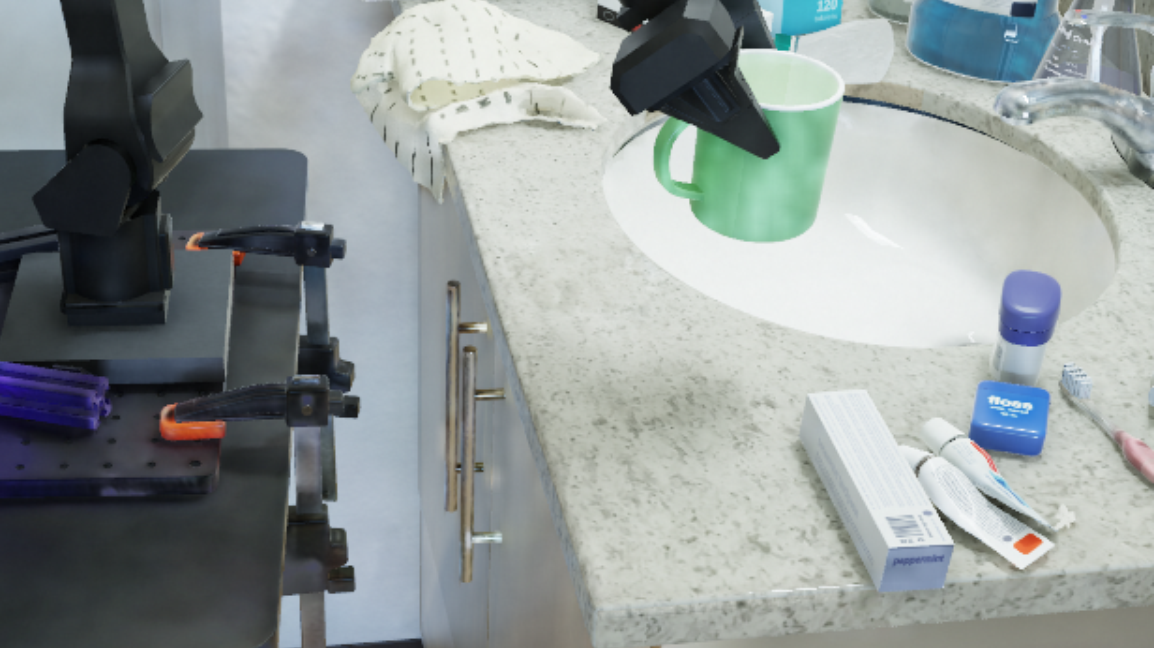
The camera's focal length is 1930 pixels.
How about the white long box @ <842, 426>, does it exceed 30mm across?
yes

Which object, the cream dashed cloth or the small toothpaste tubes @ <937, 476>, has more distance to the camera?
the cream dashed cloth

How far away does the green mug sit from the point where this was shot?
1079mm

